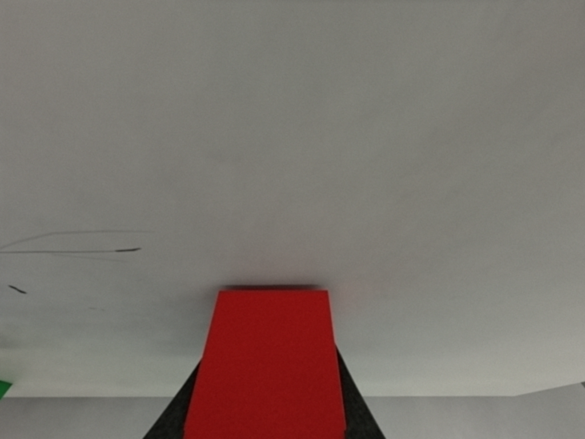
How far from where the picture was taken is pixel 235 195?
64 millimetres

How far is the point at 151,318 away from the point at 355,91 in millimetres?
156

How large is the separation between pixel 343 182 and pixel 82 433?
0.515 metres

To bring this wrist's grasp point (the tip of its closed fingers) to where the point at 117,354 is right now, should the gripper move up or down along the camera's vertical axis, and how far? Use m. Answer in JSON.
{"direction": "down", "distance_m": 0.053}

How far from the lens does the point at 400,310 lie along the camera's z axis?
120mm

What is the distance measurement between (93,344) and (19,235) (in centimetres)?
13.2

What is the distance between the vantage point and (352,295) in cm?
10.8

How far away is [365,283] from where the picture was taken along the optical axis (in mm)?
99

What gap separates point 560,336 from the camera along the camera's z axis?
5.97 inches

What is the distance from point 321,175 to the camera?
59mm

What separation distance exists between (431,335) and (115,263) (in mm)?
196

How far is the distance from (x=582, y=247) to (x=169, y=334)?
0.728 feet

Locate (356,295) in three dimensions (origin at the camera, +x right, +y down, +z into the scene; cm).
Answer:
(3.3, 3.9, 10.8)

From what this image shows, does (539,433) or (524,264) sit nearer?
(524,264)

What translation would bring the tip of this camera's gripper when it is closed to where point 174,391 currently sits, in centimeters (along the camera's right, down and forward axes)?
(-16.4, 19.1, 20.2)

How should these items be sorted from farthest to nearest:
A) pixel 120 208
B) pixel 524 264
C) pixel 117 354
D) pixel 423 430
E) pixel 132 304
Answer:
pixel 423 430, pixel 117 354, pixel 132 304, pixel 524 264, pixel 120 208

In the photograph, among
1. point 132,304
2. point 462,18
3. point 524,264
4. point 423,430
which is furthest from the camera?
point 423,430

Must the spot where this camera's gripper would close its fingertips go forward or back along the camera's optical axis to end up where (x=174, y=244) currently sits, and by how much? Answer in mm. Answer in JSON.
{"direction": "back", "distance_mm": 21}

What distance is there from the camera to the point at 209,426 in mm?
62

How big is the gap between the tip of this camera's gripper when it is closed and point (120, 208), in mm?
87

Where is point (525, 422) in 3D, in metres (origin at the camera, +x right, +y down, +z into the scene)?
(0.371, 0.322, 0.328)

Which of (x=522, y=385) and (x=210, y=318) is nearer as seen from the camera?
(x=210, y=318)

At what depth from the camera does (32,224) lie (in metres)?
0.072

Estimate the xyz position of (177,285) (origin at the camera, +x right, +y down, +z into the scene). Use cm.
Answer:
(-5.6, 3.2, 10.0)

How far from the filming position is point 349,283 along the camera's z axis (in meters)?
0.100

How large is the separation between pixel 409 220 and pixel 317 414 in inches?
2.71

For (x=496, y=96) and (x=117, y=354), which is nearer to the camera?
(x=496, y=96)
